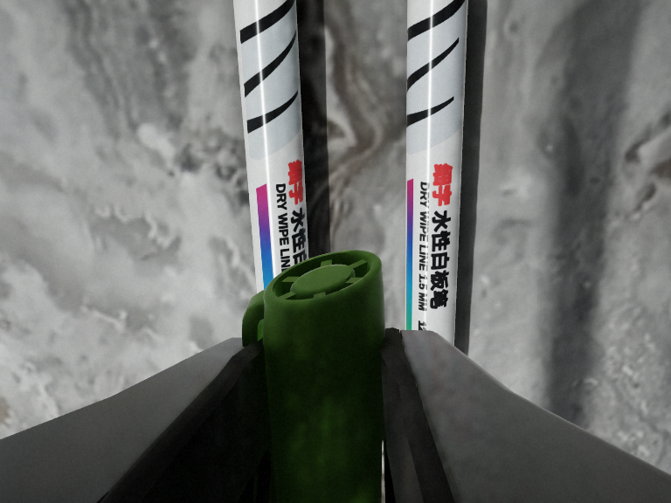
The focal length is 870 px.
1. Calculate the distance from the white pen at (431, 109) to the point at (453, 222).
My estimate is 23 mm.
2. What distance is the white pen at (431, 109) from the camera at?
I'd say 148 mm.
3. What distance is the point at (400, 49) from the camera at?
About 153 mm from the camera.
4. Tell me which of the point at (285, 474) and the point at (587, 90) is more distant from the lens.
The point at (587, 90), by depth.
